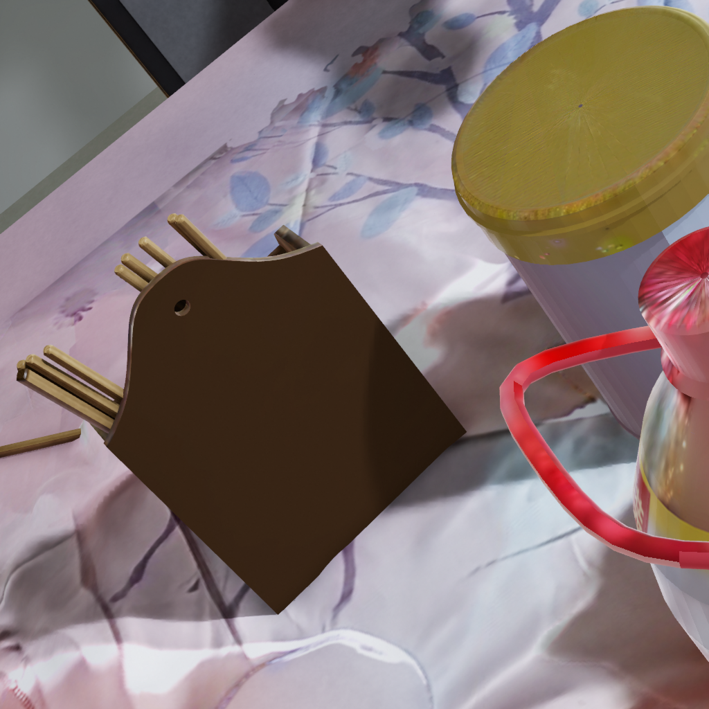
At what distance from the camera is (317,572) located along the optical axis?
0.84m

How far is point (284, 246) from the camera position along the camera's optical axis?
82.1 centimetres

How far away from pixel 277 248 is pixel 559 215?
21.5 centimetres

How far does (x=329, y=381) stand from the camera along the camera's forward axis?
31.30 inches

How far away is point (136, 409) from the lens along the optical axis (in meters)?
0.74

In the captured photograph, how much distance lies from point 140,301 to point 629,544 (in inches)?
16.40

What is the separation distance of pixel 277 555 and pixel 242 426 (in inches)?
3.24

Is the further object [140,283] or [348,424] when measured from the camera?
[348,424]

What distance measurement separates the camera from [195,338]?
2.447ft

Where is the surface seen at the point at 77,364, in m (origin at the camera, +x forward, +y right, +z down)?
(0.719, -0.124, 0.004)

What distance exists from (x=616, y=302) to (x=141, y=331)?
0.21 meters

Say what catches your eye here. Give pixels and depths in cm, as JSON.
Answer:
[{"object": "brown wooden chopstick holder", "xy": [247, 421], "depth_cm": 78.0}]

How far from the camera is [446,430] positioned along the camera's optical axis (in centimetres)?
84.6

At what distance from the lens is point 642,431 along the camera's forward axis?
41.5 centimetres

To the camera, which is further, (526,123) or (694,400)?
(526,123)

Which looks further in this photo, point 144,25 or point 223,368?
point 144,25

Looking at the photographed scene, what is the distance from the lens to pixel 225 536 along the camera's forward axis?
0.80 meters

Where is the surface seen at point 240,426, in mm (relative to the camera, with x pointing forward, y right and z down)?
(779, -55, 35)
